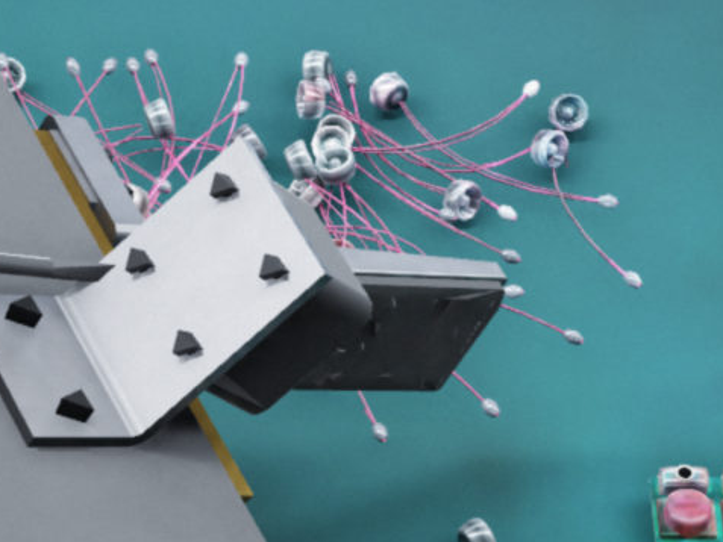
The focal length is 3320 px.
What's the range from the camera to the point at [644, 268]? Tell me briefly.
Estimated at 60.9 cm.

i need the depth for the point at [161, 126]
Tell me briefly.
Estimated at 61.1 cm.

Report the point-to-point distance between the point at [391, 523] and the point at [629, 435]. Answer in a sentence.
I'd say 4.7 cm.

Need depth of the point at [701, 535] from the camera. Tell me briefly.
About 56.1 cm from the camera.

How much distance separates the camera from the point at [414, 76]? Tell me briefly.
63.8 cm or so.

